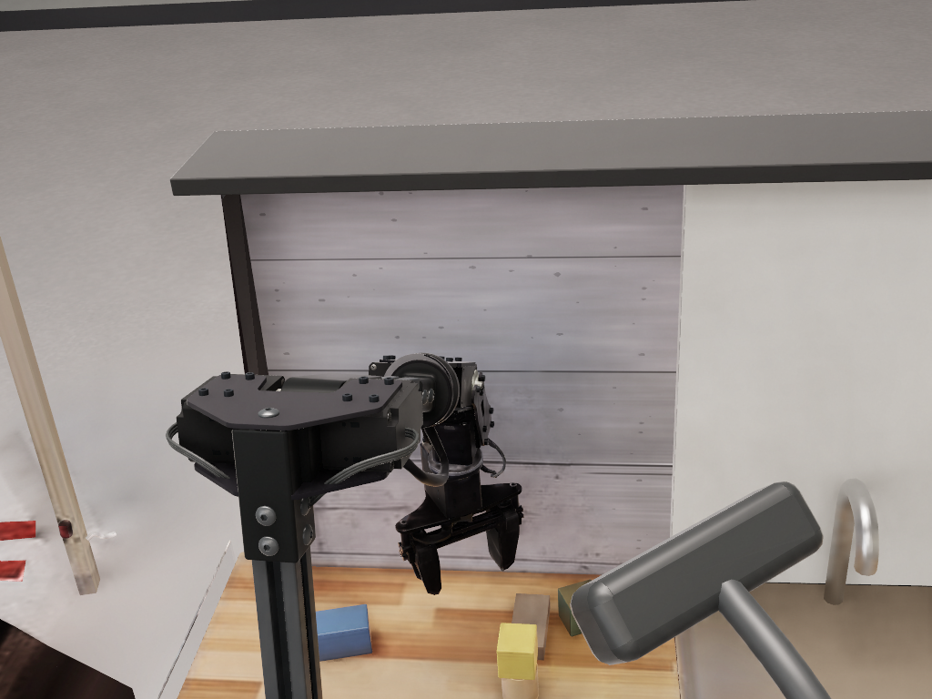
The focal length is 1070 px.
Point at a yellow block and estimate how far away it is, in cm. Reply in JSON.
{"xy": [510, 657], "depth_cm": 79.0}
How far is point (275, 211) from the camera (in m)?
0.80
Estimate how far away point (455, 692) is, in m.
0.83
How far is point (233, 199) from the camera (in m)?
0.78
